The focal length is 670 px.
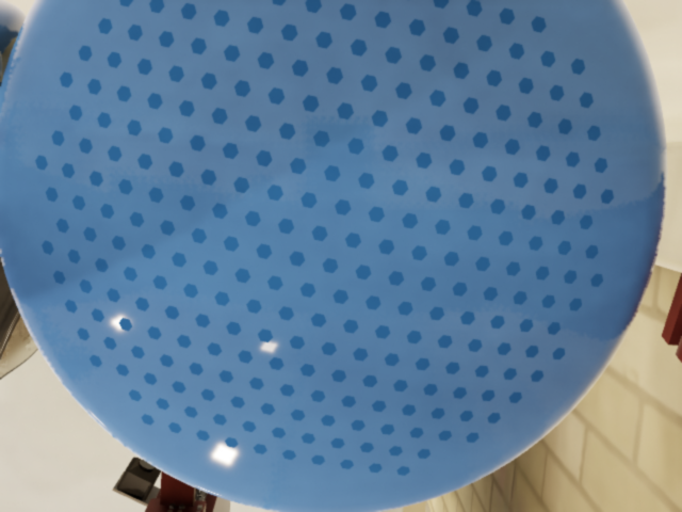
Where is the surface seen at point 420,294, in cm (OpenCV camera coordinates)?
(0.7, 0.4, 6.3)

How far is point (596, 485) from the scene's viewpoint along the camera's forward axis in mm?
680

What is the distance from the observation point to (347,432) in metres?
0.068

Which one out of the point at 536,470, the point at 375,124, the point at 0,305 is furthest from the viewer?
the point at 536,470

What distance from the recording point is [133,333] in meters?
0.066

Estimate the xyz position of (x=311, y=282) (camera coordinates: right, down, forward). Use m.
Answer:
(-0.003, 0.002, 0.062)

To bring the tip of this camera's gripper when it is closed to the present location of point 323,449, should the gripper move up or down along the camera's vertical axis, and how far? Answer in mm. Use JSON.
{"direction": "down", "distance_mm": 22}

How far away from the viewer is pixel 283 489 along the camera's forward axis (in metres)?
0.074

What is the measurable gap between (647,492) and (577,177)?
0.607m

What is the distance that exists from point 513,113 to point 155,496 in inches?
20.32

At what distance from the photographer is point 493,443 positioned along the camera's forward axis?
72 mm

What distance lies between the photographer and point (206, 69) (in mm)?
59

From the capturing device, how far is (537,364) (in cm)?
6.8

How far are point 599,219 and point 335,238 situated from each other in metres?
0.026

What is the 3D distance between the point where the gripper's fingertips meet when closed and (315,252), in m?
0.019

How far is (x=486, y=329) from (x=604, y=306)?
13mm

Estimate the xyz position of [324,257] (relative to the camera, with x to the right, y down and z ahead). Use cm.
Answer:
(-0.1, 0.0, 6.1)

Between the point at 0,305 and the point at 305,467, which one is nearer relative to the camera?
the point at 305,467

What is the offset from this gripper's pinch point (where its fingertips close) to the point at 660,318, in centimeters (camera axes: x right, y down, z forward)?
(27.4, 5.5, 49.5)

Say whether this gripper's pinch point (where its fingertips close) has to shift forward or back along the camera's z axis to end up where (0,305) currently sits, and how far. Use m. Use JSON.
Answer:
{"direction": "forward", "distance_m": 0.174}

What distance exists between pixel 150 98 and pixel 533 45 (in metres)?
0.035

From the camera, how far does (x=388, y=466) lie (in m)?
0.071

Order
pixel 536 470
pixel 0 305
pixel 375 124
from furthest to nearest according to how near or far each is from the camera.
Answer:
pixel 536 470
pixel 0 305
pixel 375 124

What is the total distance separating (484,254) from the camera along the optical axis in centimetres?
6.2

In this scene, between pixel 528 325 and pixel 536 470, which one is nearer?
pixel 528 325

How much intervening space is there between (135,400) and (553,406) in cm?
4.4
